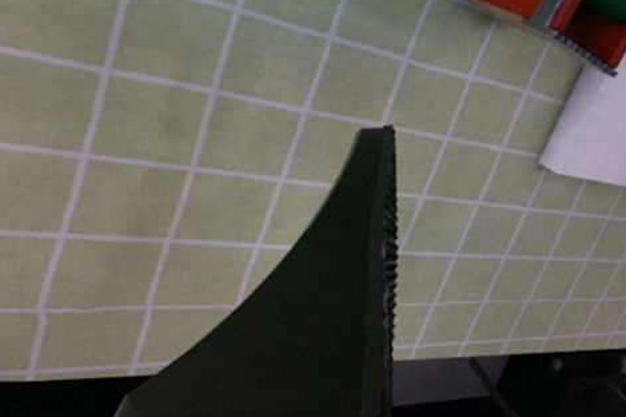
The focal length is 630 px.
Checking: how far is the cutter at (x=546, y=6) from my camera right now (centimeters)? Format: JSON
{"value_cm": 27.2}

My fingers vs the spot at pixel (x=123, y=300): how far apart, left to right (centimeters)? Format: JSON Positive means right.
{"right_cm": -17.0}

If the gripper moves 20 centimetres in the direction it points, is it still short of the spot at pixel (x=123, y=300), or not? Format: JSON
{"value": false}

